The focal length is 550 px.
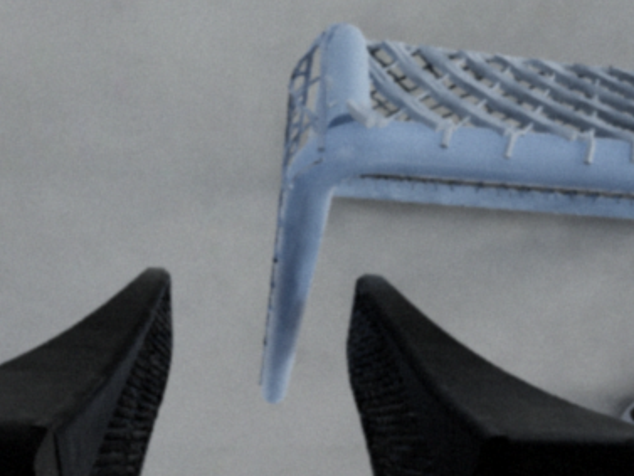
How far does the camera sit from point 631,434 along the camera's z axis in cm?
6.4

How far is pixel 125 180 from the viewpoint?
0.739 feet

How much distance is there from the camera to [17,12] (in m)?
0.203

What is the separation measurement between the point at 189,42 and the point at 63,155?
0.069m

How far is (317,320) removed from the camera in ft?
0.824

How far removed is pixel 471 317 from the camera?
0.257 m

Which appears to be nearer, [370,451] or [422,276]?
[370,451]

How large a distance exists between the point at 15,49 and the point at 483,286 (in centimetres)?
21.9

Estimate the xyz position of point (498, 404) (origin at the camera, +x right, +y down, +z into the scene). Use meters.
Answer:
(0.024, 0.022, 0.073)

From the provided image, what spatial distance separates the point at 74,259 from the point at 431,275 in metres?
0.157

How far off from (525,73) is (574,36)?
5.50 inches

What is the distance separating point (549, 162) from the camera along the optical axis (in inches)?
3.11

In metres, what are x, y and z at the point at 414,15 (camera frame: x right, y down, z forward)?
(0.038, -0.087, 0.215)

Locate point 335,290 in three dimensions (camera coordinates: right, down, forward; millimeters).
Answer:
(8, 23, 247)

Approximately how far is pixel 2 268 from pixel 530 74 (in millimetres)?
221

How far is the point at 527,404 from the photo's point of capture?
0.074m

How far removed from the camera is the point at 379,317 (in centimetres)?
10.5

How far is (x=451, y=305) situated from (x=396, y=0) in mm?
134

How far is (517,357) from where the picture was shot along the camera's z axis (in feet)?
0.869
